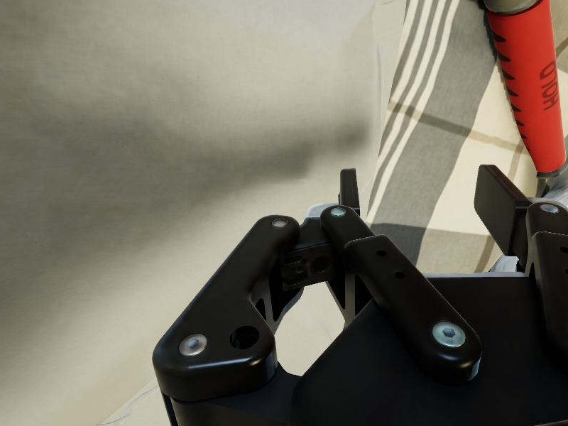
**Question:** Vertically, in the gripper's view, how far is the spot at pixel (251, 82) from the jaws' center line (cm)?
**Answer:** 4.2 cm up

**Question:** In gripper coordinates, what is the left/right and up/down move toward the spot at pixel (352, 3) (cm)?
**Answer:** 2.8 cm left, then 7.2 cm up

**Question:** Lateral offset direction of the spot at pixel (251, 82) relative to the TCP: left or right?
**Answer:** left

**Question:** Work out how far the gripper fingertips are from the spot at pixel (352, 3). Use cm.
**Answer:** around 8.7 cm

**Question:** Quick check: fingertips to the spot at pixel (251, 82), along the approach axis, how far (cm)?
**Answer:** around 0.7 cm

